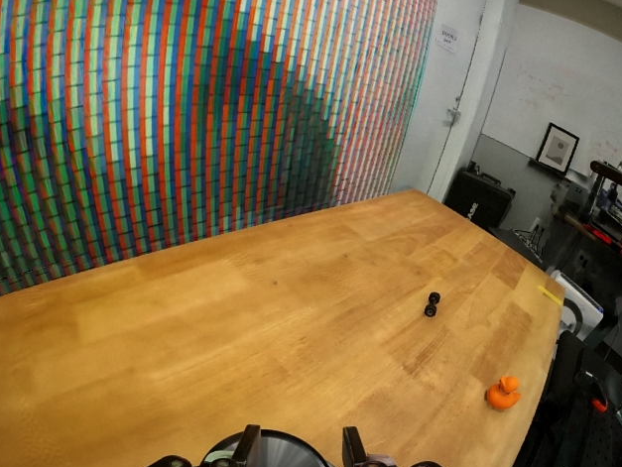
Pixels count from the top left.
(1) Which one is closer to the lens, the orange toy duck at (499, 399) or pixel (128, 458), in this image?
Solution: Going with pixel (128, 458).
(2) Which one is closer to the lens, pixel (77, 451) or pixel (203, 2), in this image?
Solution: Going with pixel (77, 451).
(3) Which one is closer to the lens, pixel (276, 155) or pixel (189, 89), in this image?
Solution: Going with pixel (189, 89).
